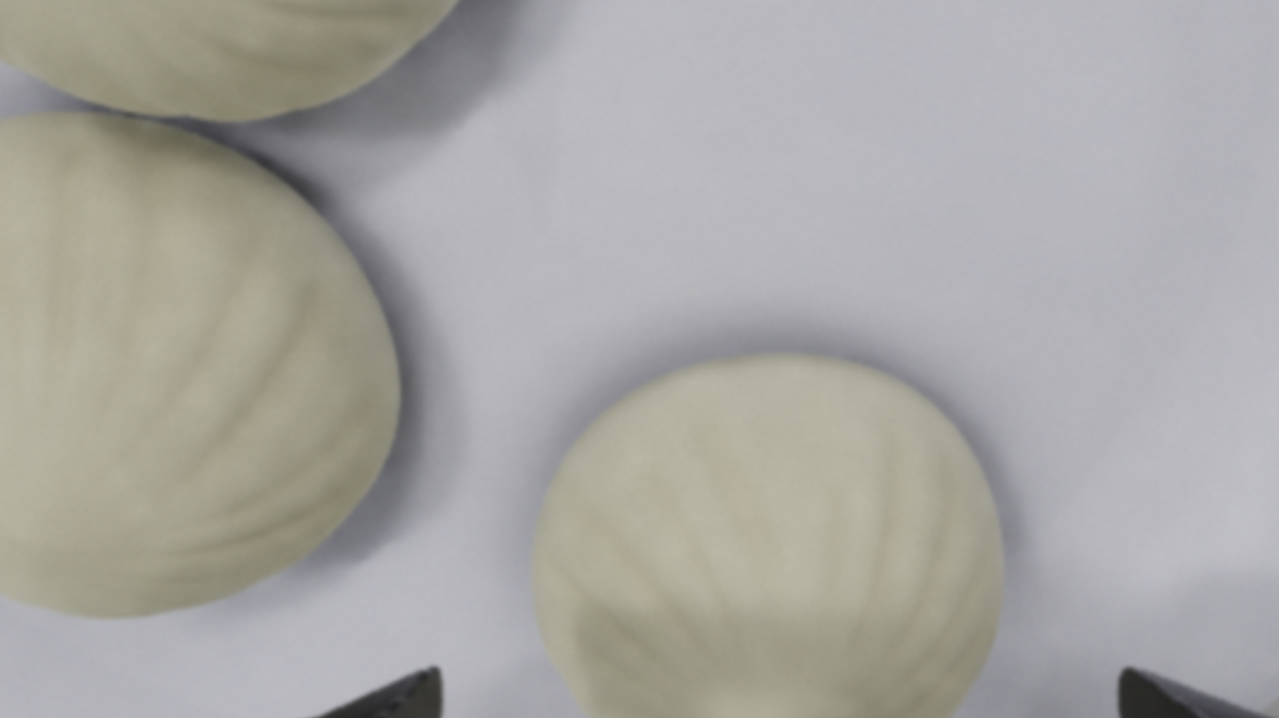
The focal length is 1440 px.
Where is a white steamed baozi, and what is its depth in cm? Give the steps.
Pixel: (743, 497)
Endpoints: (531, 576), (1003, 576)
Size in the image = 1003 - 531 = 472 px
Actual size ≈ 7.4 cm
Distance from the camera = focal length × actual size / size in the image = 1440 × 7.4 / 472 = 22.6 cm
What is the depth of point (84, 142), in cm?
19.4
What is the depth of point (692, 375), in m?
0.22
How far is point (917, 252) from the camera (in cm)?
22.2
